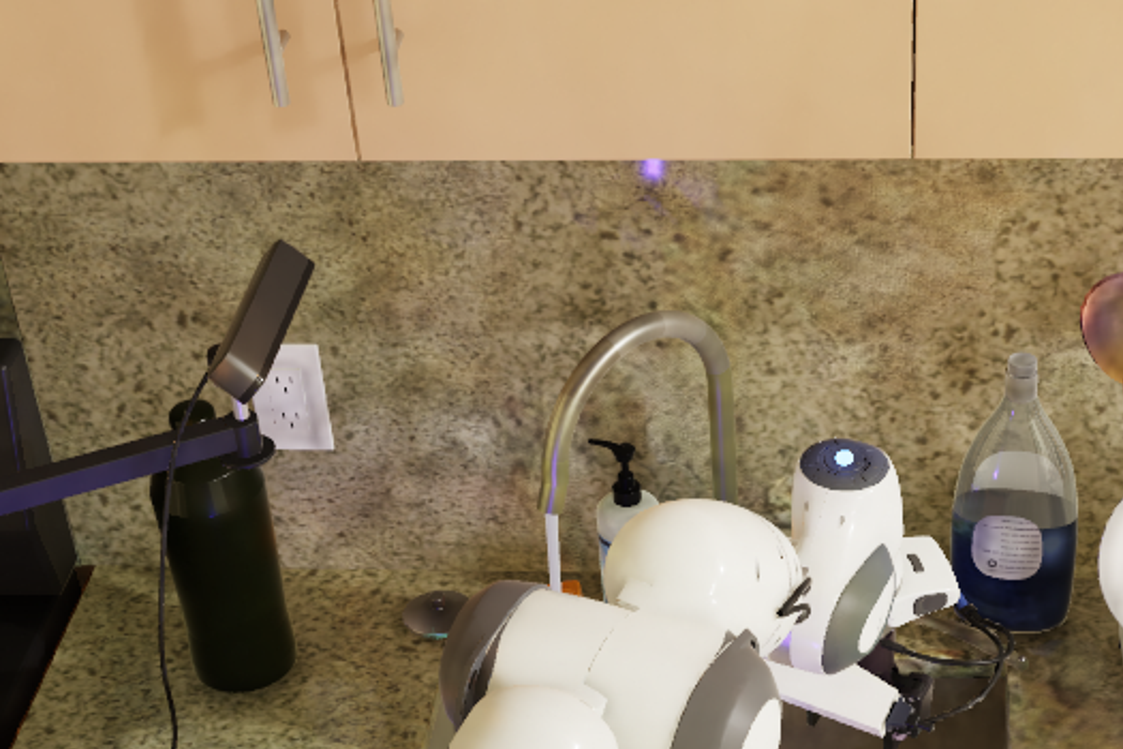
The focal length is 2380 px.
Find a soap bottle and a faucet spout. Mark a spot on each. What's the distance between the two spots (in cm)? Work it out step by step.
Soap bottle: pixel (989, 533), depth ≈ 211.9 cm
Faucet spout: pixel (612, 352), depth ≈ 195.4 cm
Gap across the image ≈ 35.9 cm
Depth gap = 211.9 − 195.4 = 16.5 cm
Straight-line distance = √(gap across the image² + depth gap²) = √(35.9² + 16.5²) = 39.5 cm
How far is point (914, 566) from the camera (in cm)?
194.0
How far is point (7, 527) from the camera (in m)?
2.212
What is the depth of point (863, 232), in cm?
203.7
